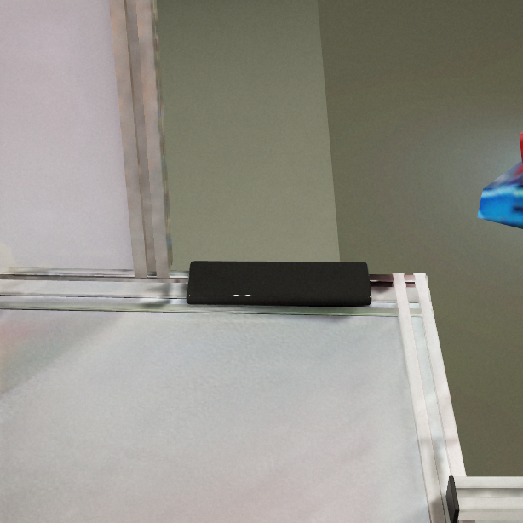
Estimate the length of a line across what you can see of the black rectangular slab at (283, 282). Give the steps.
Real size ≈ 15.1 cm
Endpoints: (187, 282), (369, 283)
Apparent size = √((369 − 187)² + (283 − 282)²) = 182 px
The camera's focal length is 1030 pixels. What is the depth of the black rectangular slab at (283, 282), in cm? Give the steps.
Depth = focal length × real size ÷ apparent size = 1030 × 15.1 ÷ 182 = 85.5 cm
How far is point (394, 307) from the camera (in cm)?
85.0
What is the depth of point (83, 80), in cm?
78.4
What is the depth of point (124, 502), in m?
0.670
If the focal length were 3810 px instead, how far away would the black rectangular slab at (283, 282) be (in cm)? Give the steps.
Depth = focal length × real size ÷ apparent size = 3810 × 15.1 ÷ 182 = 316.1 cm
